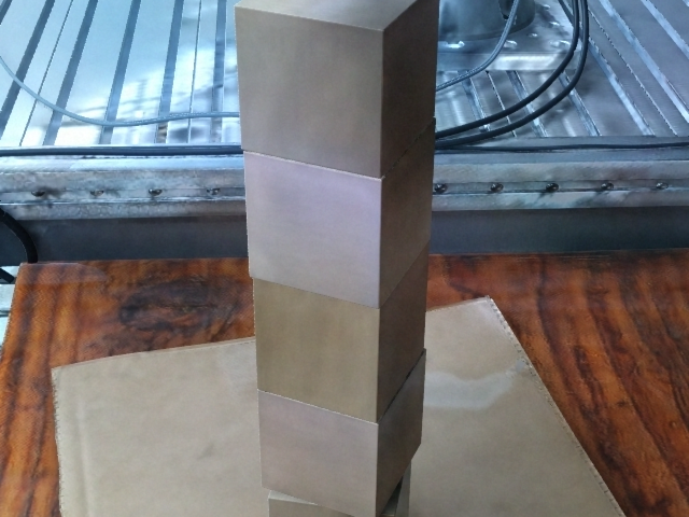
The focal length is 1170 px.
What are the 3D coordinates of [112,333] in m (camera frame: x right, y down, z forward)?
(-0.153, 0.049, 0.771)

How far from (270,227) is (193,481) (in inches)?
8.87

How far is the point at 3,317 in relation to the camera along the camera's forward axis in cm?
80.4

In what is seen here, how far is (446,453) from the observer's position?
66.5 cm

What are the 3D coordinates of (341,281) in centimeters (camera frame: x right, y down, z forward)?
(-0.1, 0.9, 47.0)

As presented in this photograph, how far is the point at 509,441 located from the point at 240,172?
27.4 centimetres

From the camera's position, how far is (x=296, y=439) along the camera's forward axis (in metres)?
0.529

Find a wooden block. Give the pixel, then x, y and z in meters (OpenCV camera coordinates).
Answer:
[345, 213], at (0.000, -0.017, 0.453)

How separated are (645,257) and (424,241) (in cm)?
38.8

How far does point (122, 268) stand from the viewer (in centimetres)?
83.1

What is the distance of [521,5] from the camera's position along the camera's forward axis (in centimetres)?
100.5

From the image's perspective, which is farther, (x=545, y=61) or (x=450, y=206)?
(x=545, y=61)

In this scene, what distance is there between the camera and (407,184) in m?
0.468

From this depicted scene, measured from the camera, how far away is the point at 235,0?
110.2 centimetres

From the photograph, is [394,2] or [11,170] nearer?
[394,2]

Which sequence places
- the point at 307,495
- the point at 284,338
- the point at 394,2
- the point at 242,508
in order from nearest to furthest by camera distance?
1. the point at 394,2
2. the point at 284,338
3. the point at 307,495
4. the point at 242,508

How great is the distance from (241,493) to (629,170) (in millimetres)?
380

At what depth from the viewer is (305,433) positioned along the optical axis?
52.4cm
